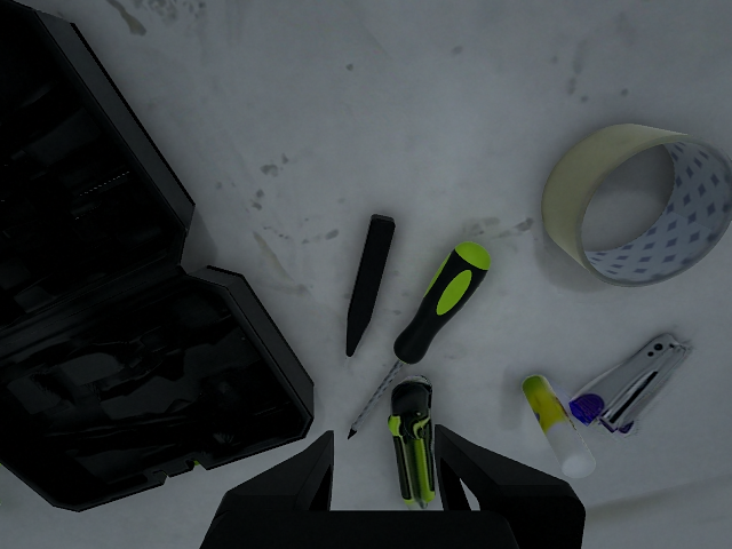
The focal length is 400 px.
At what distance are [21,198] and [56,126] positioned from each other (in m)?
0.06

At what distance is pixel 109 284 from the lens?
0.25 m

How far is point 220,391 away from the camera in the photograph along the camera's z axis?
12.76 inches

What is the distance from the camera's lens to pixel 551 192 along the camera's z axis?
0.25 metres

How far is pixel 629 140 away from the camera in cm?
21.1

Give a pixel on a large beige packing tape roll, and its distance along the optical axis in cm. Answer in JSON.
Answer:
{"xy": [573, 191], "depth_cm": 22.4}

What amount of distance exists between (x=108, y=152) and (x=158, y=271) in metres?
0.07

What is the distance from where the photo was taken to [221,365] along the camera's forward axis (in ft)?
0.95

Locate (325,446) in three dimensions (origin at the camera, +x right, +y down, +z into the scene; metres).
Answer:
(-0.015, 0.062, 0.146)

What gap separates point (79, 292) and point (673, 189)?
390mm

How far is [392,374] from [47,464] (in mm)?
305

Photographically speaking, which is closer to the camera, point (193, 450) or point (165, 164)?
point (165, 164)

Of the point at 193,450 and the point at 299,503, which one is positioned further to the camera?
the point at 193,450

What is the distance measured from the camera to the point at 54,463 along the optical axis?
34.8cm

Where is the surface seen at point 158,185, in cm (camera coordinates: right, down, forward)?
(-11.5, -4.9, 22.4)

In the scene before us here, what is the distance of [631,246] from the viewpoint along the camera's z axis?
0.27 m

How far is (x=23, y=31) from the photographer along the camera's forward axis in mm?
197

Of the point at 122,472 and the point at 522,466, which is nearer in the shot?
the point at 522,466

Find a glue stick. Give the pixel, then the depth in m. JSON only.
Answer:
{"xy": [542, 410], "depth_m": 0.294}
